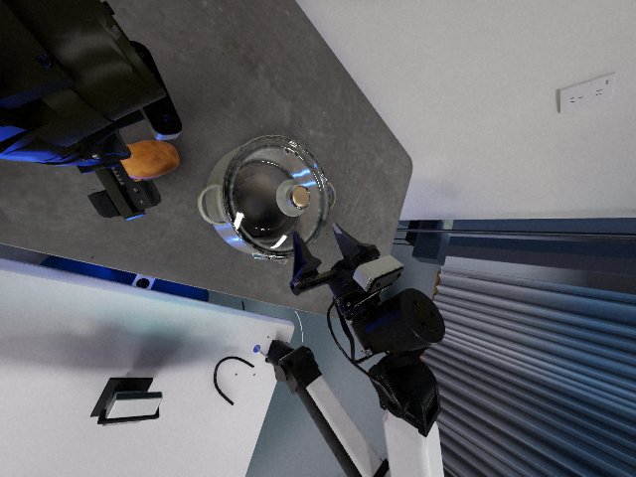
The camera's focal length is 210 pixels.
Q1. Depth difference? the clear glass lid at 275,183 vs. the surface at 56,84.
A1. 0.280 m

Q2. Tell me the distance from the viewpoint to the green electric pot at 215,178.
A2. 0.388 m

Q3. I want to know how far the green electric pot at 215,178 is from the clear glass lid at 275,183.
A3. 0.112 m

